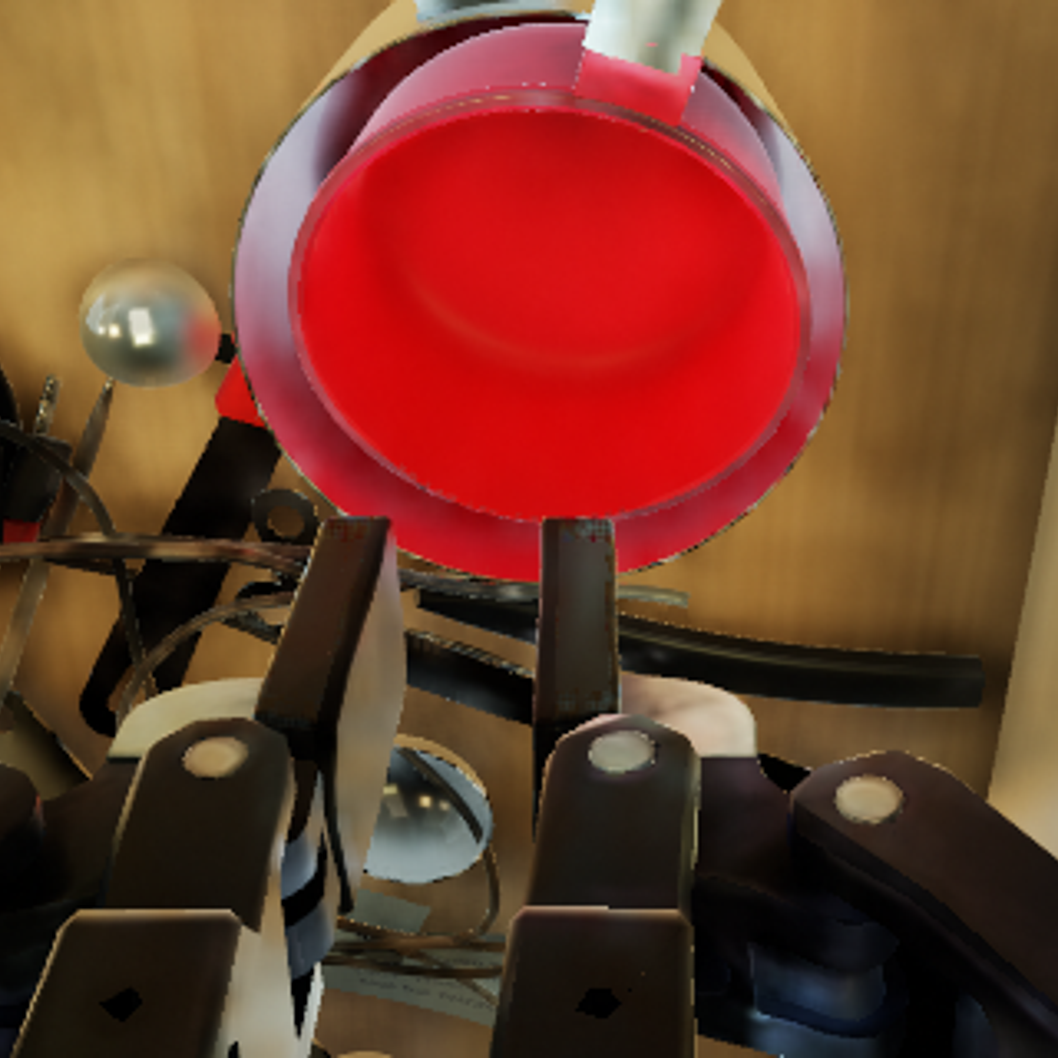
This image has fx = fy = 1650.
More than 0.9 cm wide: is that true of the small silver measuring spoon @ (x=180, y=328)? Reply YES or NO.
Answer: YES
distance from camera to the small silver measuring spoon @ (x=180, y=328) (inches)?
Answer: 10 in
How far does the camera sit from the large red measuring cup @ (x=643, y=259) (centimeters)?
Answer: 26 cm
